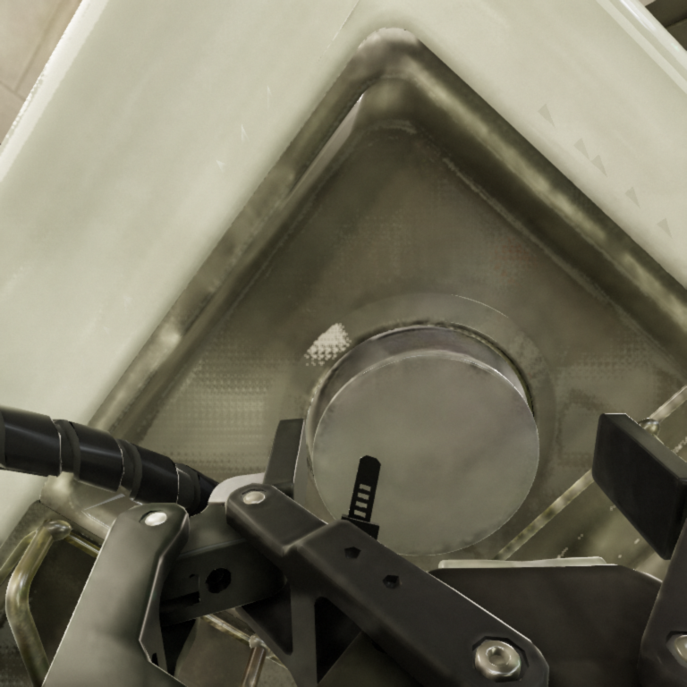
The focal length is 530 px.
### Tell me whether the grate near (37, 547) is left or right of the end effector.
left

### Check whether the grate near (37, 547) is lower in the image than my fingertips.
yes

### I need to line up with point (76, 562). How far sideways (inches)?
left: 6.2

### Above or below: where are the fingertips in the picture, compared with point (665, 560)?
above

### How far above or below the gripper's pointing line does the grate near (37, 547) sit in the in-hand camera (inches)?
down: 2.4

